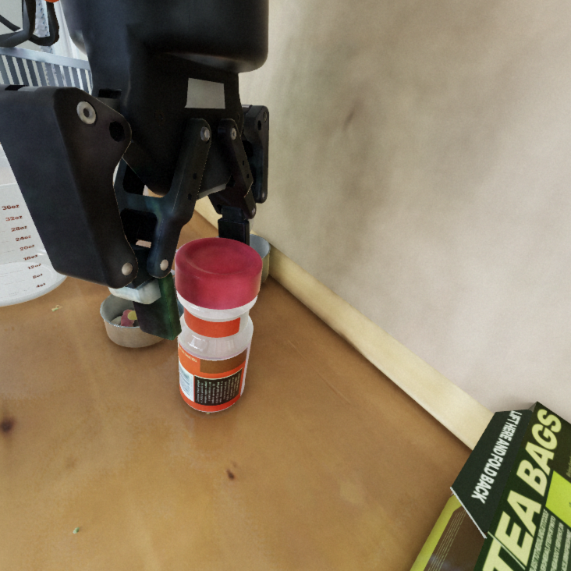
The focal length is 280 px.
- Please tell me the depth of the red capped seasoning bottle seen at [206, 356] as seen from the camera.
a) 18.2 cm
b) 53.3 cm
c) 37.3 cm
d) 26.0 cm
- a
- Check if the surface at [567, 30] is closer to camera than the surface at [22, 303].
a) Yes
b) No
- a
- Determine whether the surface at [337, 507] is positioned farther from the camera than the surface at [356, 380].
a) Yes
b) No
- b
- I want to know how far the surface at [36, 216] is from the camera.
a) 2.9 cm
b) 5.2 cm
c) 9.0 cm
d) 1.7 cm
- c
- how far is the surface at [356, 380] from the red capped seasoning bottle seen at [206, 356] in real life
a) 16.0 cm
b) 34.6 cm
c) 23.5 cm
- a
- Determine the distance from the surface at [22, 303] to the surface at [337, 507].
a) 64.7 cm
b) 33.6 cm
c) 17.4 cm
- b
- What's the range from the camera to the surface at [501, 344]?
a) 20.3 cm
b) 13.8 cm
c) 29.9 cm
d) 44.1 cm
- a
